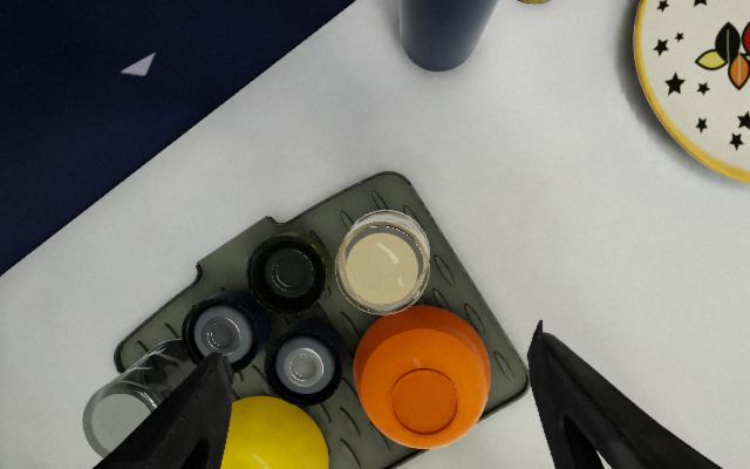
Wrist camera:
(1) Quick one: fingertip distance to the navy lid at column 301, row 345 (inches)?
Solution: 8.7 in
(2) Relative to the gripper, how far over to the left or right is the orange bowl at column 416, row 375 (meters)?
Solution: right by 0.031 m
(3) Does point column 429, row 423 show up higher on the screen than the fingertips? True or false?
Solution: false
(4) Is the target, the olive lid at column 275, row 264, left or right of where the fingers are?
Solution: left
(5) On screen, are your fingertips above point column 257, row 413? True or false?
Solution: true
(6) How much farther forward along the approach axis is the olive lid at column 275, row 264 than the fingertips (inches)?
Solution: 6.9 in
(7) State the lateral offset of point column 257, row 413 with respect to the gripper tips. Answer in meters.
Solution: left by 0.100 m
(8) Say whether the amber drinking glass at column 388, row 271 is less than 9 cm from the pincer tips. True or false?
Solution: false
